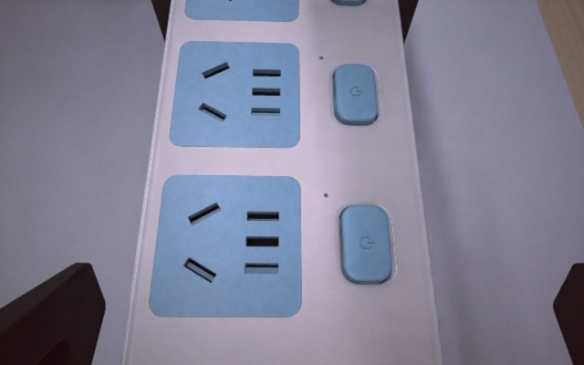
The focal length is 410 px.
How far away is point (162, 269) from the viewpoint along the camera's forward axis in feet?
0.31

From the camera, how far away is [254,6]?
4.91 inches

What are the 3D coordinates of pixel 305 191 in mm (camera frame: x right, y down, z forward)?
(3, 2, 103)

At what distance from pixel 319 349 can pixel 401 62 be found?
8.0 centimetres

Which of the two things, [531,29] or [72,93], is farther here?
[531,29]

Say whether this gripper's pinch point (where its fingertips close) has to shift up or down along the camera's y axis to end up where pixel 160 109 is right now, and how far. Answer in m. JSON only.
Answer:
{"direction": "up", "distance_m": 0.041}

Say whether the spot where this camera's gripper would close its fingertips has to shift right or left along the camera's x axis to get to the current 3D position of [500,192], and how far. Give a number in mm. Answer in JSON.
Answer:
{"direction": "right", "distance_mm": 119}

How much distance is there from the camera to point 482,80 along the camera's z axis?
28.7 cm

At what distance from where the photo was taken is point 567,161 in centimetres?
26.3

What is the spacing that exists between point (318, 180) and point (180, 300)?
0.04 meters

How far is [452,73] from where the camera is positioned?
0.29 metres

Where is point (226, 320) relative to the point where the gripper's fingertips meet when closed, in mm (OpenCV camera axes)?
(-23, 9, 2)

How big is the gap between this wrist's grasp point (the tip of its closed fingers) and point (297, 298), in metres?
0.01

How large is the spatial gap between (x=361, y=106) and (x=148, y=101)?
0.668ft

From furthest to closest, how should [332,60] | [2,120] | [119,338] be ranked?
[2,120] > [119,338] > [332,60]

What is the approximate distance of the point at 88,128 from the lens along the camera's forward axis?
26.7 cm

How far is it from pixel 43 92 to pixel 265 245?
0.25 meters

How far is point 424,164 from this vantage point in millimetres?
260

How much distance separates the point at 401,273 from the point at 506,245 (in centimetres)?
17.5

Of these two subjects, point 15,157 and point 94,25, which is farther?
point 94,25

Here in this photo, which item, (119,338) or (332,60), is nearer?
(332,60)

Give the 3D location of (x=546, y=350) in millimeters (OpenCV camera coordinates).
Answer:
(133, 88, 218)

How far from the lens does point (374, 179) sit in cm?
10.5

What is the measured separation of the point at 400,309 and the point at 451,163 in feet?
0.62

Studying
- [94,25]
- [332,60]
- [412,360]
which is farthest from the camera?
[94,25]

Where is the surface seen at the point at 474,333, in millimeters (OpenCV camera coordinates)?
(97, 80, 221)

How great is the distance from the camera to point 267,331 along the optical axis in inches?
3.57
